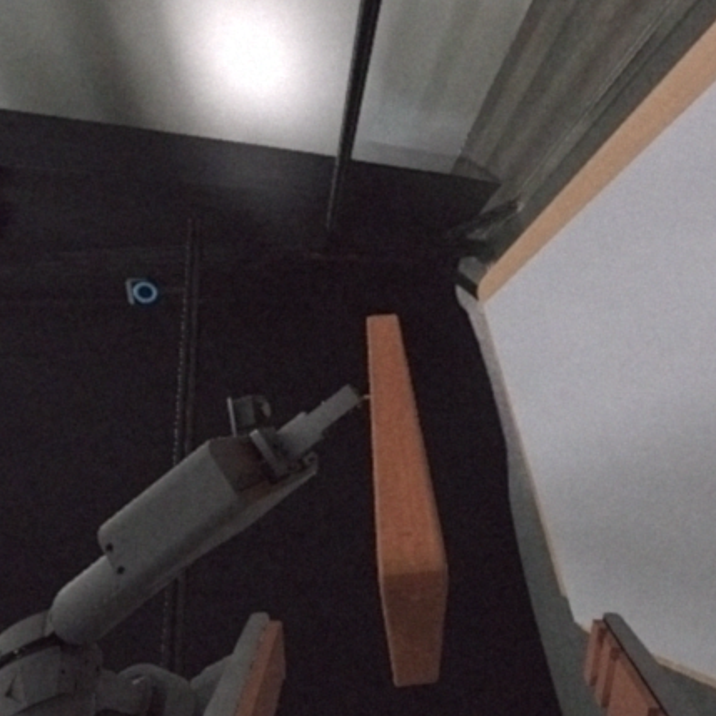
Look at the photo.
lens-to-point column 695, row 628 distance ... 0.31 meters
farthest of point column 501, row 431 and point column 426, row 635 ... Point column 501, row 431
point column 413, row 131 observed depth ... 1.51 meters
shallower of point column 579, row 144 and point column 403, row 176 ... Point column 579, row 144
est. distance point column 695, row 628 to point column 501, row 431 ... 1.22 meters
